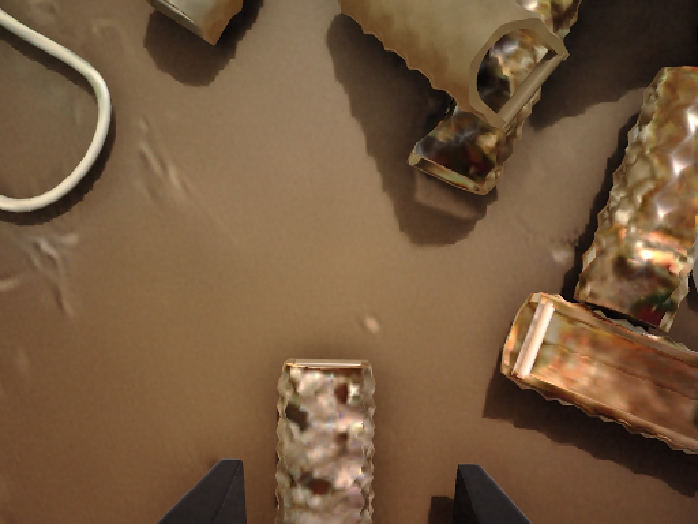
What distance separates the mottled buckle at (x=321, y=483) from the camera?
I'd estimate 11.2cm.

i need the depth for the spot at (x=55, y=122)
12.7cm from the camera.

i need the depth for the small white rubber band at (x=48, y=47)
The depth is 12.3cm.

